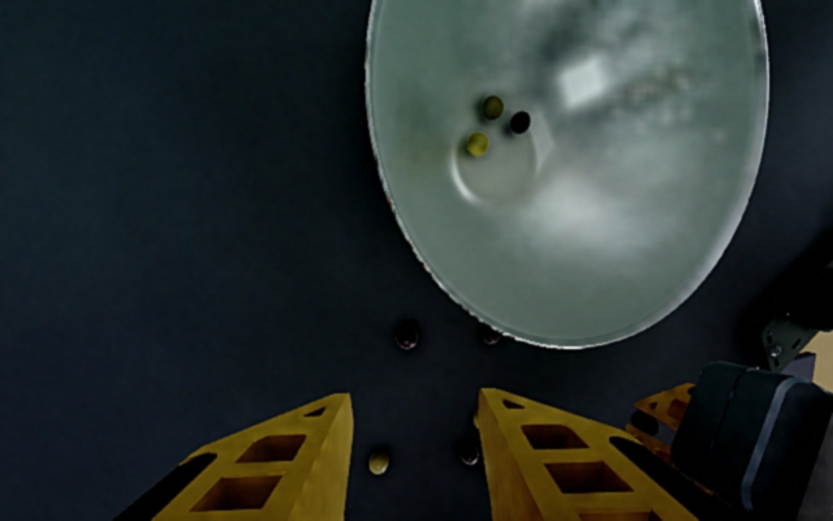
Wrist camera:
Pointing the TCP at the surface at (199,14) means moving it in the image up.
Of the surface at (717,327) and the surface at (546,14), the one closer to the gripper's fingertips is the surface at (546,14).
The side offset from the fingertips to the surface at (199,14) works out to 11 cm left.
